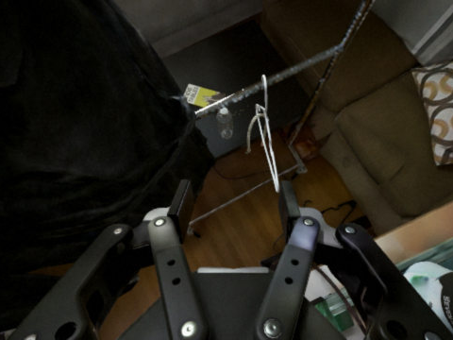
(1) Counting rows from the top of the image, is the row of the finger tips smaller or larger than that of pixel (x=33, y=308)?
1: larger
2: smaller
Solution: 2
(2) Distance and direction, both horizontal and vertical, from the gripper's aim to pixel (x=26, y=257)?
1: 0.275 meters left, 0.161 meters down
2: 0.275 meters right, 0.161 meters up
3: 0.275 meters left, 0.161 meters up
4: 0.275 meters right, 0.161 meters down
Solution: 1
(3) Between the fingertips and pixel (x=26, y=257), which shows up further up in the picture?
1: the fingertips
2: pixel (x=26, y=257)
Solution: 1
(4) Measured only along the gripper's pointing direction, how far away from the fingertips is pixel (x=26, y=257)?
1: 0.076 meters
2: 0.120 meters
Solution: 1
